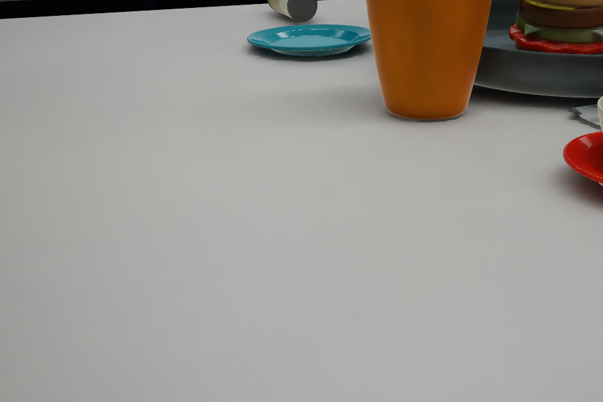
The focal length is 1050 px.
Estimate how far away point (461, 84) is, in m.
0.632
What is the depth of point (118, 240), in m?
0.463
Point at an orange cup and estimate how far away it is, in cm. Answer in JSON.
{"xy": [413, 64], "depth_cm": 62.0}
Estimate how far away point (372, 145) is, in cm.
59.3
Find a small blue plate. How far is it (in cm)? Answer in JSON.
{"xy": [305, 44], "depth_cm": 82.9}
